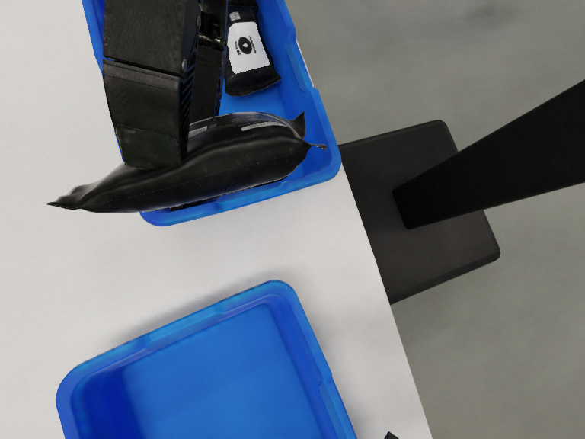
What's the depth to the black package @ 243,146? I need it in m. 0.131 meters
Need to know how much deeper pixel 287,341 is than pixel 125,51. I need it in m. 0.259 meters
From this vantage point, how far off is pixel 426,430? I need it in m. 0.388 meters
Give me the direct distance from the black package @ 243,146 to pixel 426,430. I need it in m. 0.454 meters
